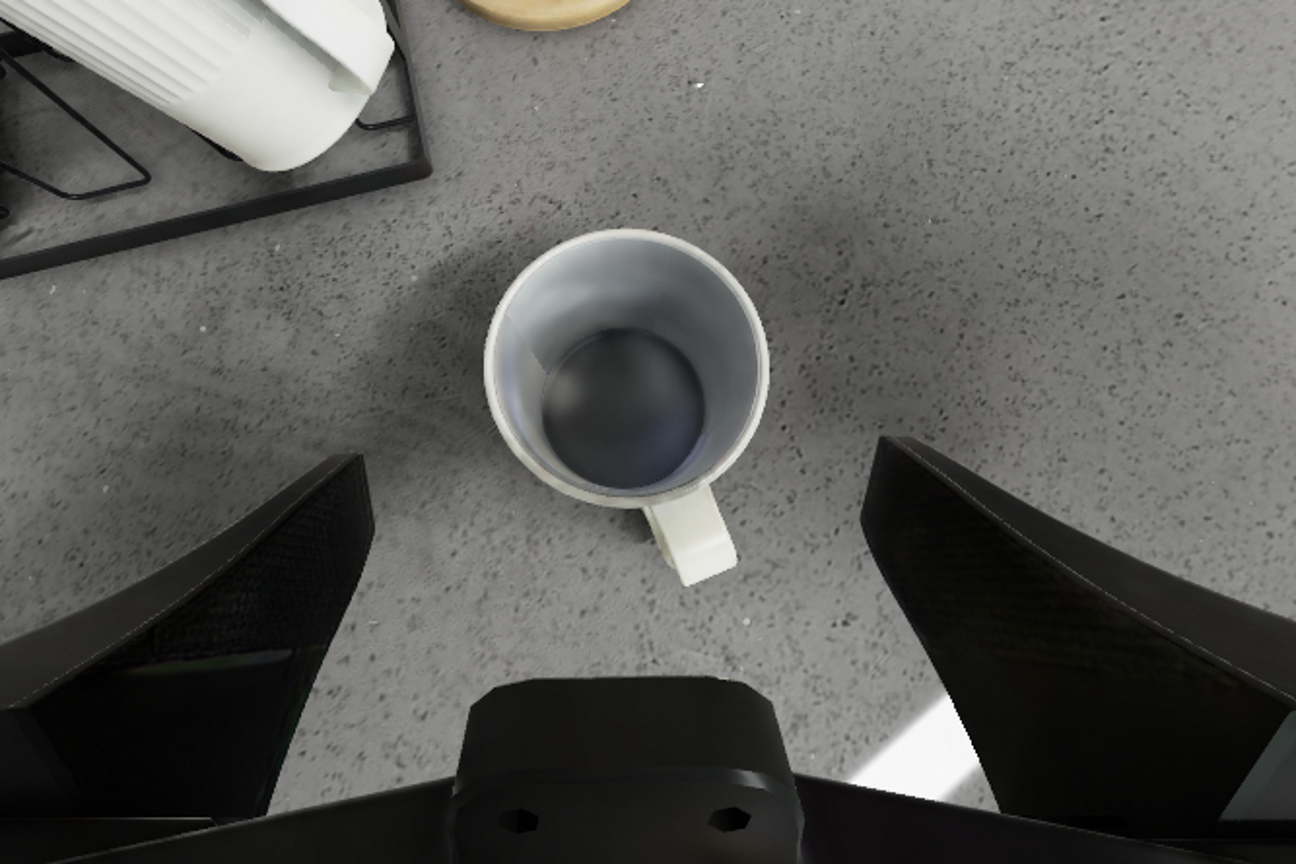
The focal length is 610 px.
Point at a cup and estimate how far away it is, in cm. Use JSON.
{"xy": [624, 350], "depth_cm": 26.8}
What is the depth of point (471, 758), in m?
0.036
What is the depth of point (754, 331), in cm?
17.3
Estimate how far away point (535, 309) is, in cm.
20.2
